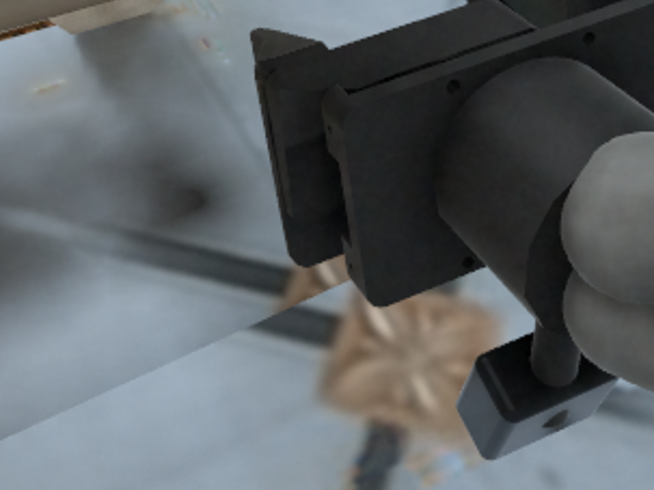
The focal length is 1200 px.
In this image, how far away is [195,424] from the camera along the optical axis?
51.2 centimetres

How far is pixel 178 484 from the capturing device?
49.7cm

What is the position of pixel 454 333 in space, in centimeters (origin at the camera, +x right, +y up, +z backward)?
(5.7, -3.9, -53.7)

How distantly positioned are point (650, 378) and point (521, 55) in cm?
8.6

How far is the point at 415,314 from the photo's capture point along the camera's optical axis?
0.543m

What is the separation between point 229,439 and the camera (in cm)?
50.8

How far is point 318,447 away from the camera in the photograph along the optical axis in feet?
1.659

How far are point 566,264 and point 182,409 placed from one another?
0.886 ft

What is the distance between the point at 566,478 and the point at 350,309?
119 millimetres

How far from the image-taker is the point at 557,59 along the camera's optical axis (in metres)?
0.305

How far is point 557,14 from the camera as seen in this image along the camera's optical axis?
2.143 feet

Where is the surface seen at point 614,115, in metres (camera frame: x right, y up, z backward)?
(0.067, 0.030, -0.279)

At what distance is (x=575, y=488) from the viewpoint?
49.5 centimetres

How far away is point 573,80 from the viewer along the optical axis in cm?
29.4

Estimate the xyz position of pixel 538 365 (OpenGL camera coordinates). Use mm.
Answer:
(61, -35, -348)

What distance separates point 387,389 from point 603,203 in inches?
10.78
